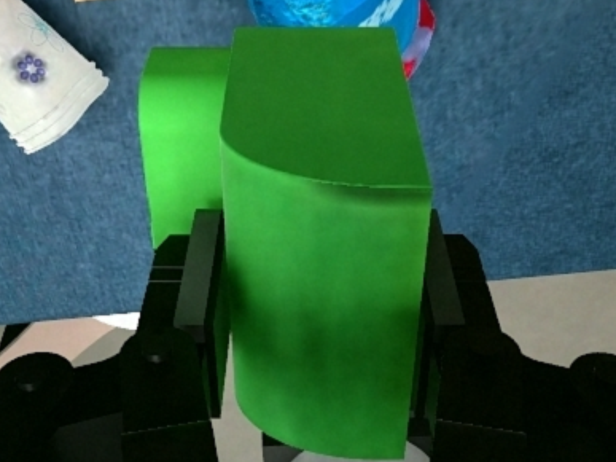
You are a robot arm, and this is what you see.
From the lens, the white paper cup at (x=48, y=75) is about 50.9 cm away.
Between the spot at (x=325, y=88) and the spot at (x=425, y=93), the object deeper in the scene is the spot at (x=425, y=93).
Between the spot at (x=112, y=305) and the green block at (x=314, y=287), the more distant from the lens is the spot at (x=112, y=305).
